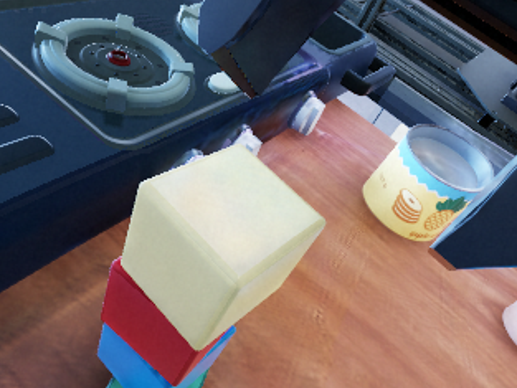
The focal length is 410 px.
- estimated width of the yellow cube at 246,222 (centimetres): 4
- the yellow cube at 246,222-the stove knob at 311,111 closer to camera: yellow cube
